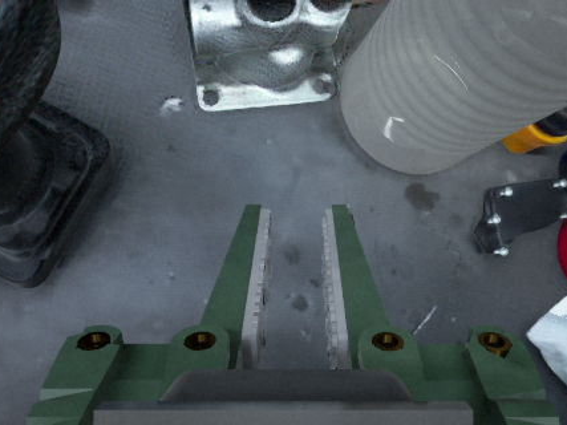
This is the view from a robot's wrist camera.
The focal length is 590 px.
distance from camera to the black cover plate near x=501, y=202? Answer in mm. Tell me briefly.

Somewhere near 310 mm.

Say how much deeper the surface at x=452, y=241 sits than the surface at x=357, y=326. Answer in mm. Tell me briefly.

182 mm.

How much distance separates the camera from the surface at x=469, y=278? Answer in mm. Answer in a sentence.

Its depth is about 304 mm.

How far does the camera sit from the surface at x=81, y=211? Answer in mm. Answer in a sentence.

The depth is 262 mm.

